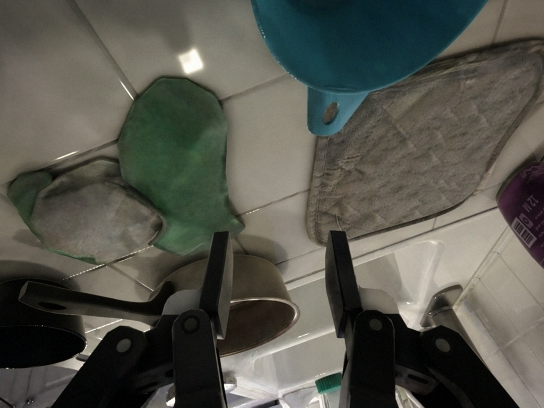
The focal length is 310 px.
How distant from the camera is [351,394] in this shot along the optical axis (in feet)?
0.258

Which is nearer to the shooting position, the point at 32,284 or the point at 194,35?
the point at 194,35

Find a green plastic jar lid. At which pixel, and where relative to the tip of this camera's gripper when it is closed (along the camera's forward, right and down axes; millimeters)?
(324, 386), offset (910, 171, 598)

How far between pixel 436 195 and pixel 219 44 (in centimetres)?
26.4

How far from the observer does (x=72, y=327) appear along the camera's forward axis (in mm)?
264

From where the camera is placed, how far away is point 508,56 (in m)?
0.215

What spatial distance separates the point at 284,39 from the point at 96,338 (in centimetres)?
41.7

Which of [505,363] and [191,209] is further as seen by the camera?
[505,363]

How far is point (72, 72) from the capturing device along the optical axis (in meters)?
0.156

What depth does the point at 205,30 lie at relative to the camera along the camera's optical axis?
15.7 centimetres

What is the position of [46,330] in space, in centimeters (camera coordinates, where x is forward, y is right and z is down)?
(31.0, -22.4, 12.6)

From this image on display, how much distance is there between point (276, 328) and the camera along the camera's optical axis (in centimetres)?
38.3

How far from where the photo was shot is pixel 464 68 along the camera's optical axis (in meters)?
0.210

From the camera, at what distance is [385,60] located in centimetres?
14.6

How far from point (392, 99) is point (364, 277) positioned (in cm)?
63.2

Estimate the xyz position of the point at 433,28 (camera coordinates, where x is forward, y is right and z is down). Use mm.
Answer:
(138, 72, -78)

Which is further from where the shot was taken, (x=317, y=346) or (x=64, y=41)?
(x=317, y=346)

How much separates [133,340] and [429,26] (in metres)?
0.169
